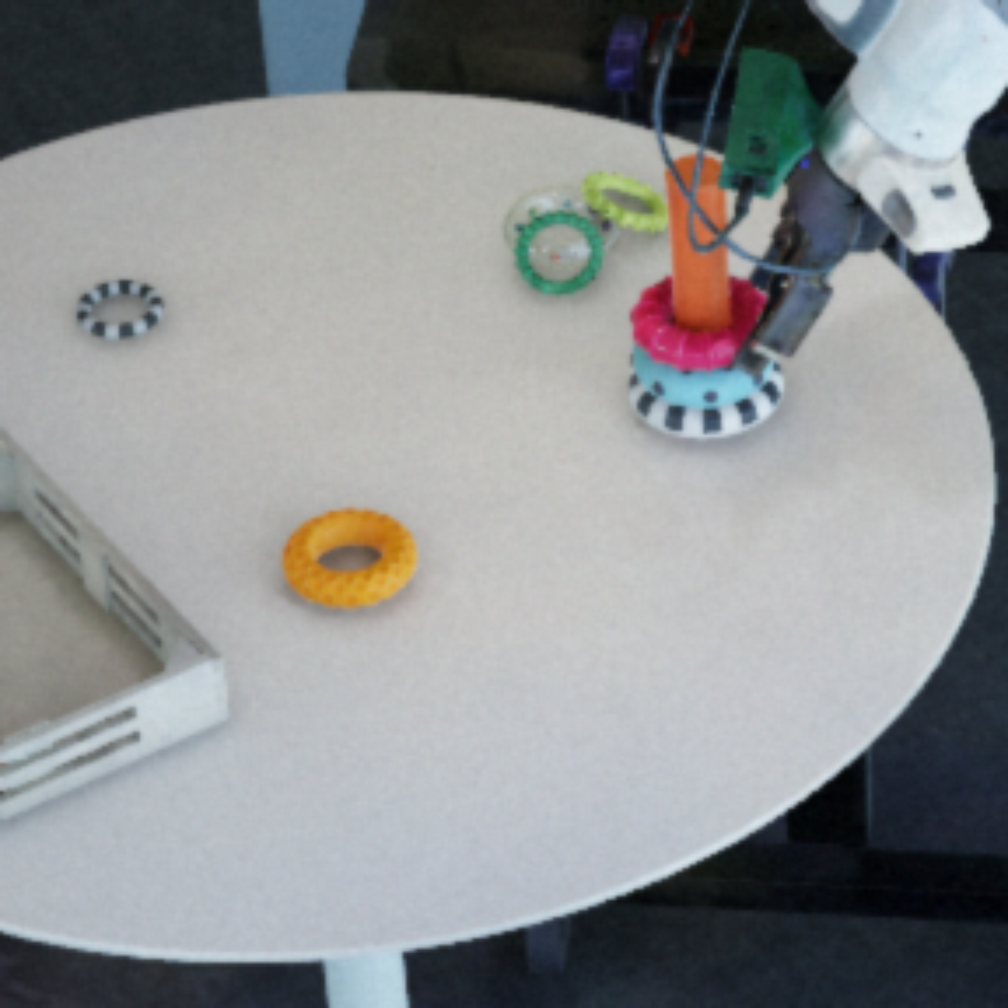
Query: Give your best guess for how wide the orange ring located at (x=334, y=582) is.
a: 0.09 meters
b: 0.05 meters
Result: a
Query: depth from camera for the blue ring located at (x=684, y=393)
a: 9.35 meters
b: 13.95 meters
c: 6.27 meters
d: 4.20 meters
Result: d
Query: How far away does the clear ring rattle located at (x=551, y=201) sit from the point where this was shot?
a: 3.15 meters
b: 4.42 meters
Result: b
